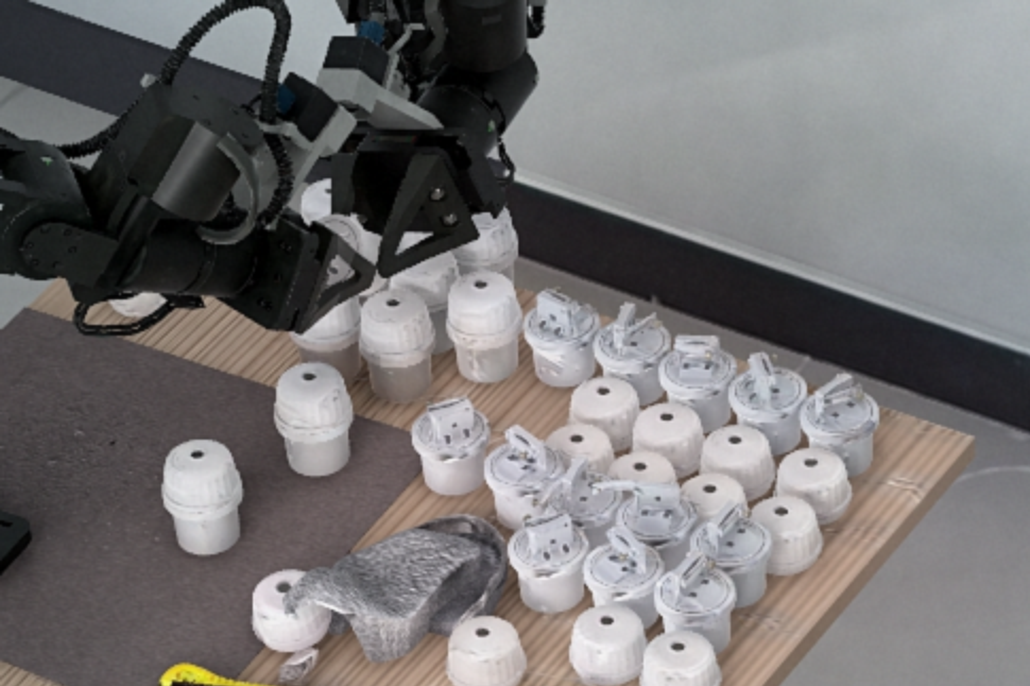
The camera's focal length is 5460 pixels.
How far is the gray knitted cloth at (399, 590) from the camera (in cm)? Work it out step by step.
True size ≈ 6.7 cm
Opposite edges: (379, 542), (421, 639)
Size in the image = √((421 − 379)² + (639 − 542)²) = 106 px
Distance = focal length × true size / size in the image = 5460 × 6.7 / 106 = 345.1 cm
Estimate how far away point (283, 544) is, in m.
3.421
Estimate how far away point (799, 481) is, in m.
3.399
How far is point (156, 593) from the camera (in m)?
3.391
